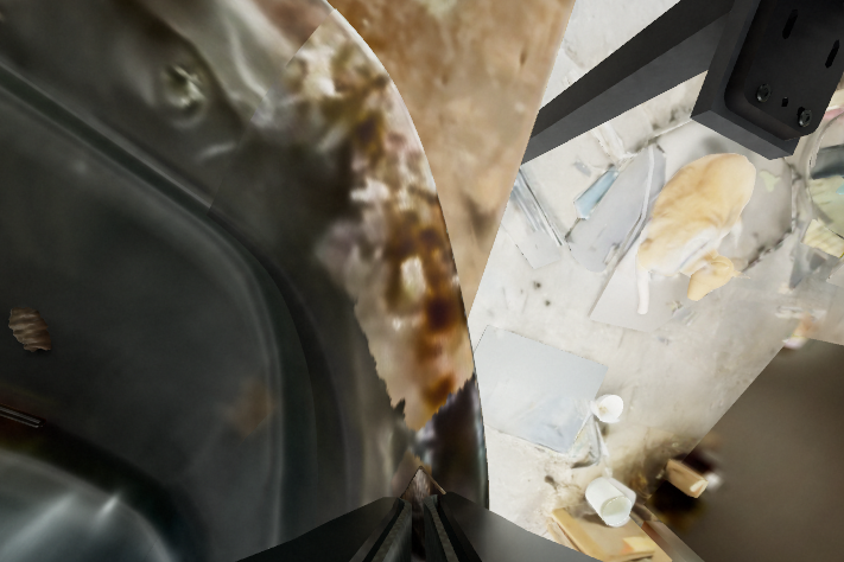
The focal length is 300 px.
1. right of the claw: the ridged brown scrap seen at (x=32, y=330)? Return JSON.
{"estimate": false}
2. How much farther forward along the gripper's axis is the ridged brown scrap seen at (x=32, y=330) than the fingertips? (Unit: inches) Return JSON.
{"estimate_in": 1.3}
